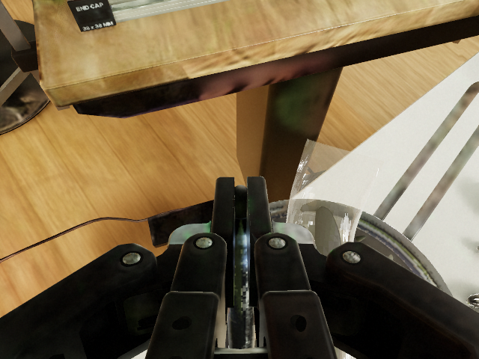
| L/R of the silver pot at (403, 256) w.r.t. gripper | Right. |
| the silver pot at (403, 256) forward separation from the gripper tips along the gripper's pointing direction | 6.3 centimeters. |
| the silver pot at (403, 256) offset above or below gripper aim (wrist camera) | 8.0 centimeters down. |
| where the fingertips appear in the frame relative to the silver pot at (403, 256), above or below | Above. |
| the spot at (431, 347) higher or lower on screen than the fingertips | Lower. |
